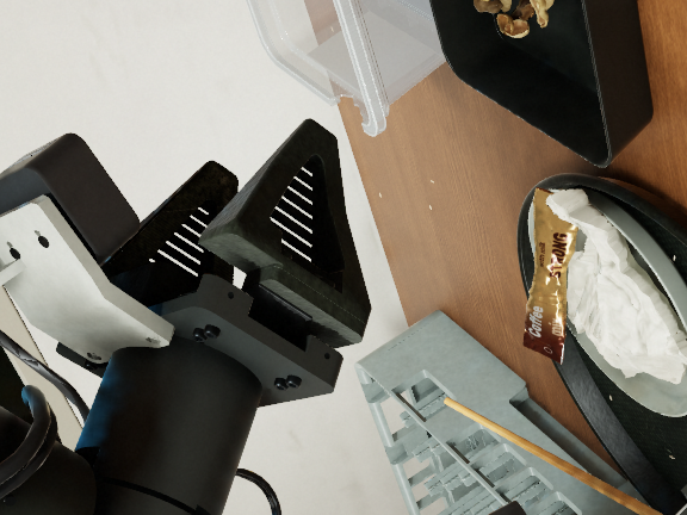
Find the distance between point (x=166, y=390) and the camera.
48.9 cm
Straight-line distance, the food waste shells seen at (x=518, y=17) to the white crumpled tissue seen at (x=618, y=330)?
22.5 cm
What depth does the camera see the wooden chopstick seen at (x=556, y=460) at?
99.7 cm
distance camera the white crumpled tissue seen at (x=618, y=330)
95.6 cm
